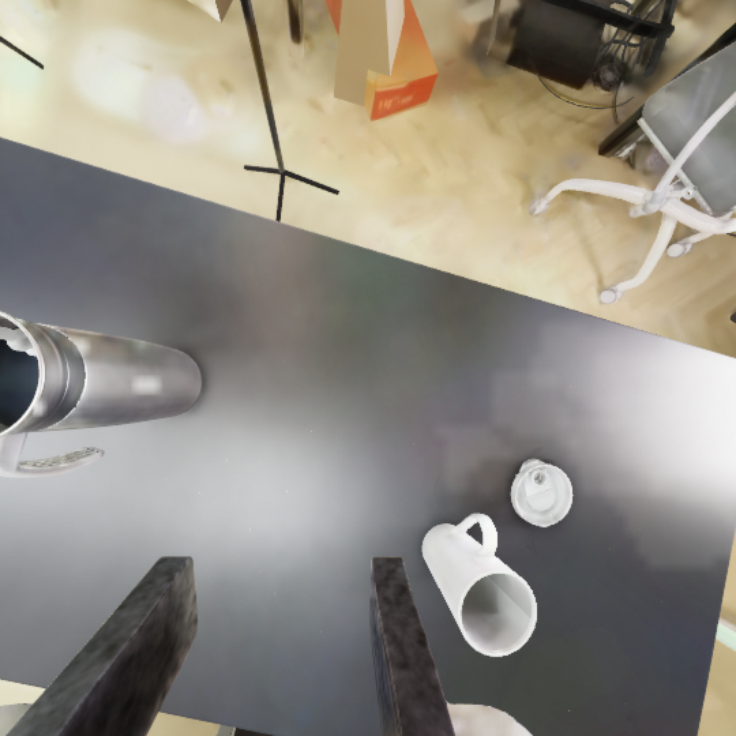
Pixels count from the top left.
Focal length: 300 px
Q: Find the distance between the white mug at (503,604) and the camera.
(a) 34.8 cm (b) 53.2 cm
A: a
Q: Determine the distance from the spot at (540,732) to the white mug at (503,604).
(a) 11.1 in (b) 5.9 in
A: a
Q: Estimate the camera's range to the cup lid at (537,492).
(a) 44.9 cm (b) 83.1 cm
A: a
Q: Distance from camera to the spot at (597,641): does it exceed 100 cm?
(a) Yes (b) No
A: b
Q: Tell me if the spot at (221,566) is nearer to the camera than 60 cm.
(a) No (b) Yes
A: b
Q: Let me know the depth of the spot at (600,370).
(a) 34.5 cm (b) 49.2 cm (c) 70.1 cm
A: b
